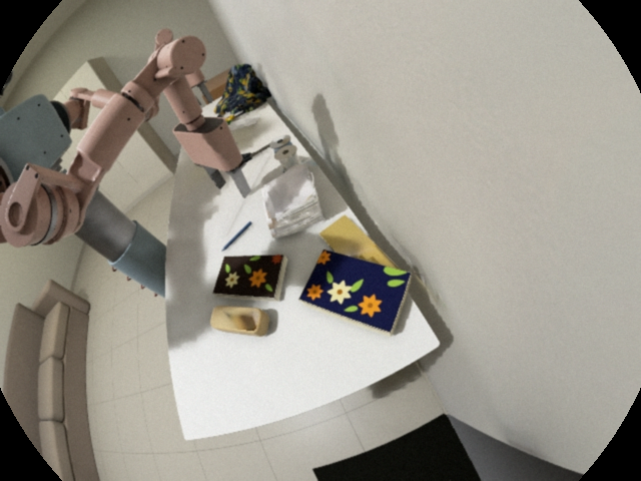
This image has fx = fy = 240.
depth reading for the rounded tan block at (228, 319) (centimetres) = 39.5
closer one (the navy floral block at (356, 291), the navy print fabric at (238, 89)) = navy floral block
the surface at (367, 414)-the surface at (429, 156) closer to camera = surface at (429, 156)
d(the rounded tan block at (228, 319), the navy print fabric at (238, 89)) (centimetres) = 128.6
